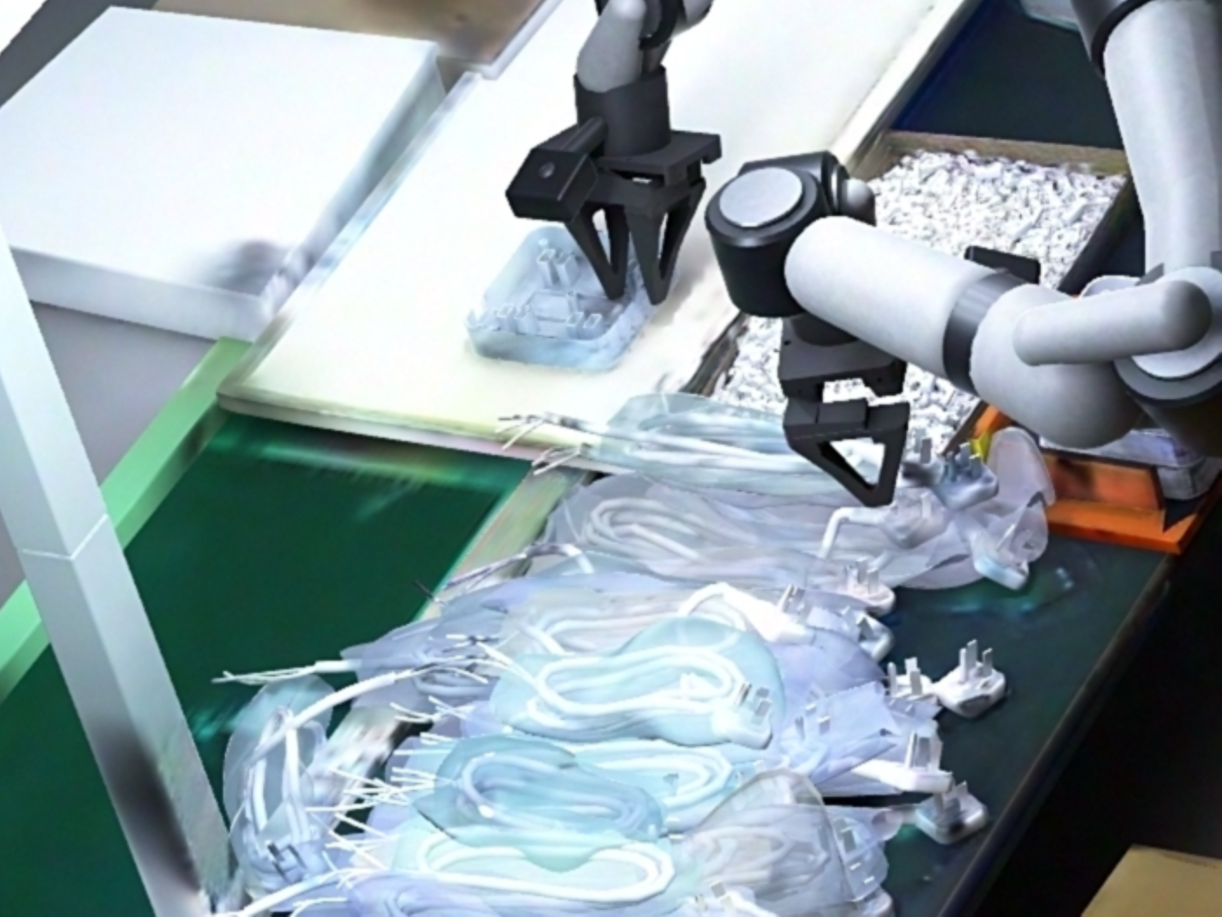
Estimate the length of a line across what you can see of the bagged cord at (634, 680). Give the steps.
True size ≈ 16.8 cm
Opposite edges: (500, 677), (782, 684)
Apparent size = √((782 - 500)² + (684 - 677)²) = 282 px
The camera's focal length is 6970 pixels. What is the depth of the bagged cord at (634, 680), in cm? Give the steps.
Depth = focal length × true size / apparent size = 6970 × 16.8 / 282 = 415.2 cm
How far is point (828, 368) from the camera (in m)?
3.749
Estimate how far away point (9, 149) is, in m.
4.622
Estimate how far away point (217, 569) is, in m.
4.285
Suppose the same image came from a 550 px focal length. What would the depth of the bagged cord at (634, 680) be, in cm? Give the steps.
Depth = focal length × true size / apparent size = 550 × 16.8 / 282 = 32.8 cm
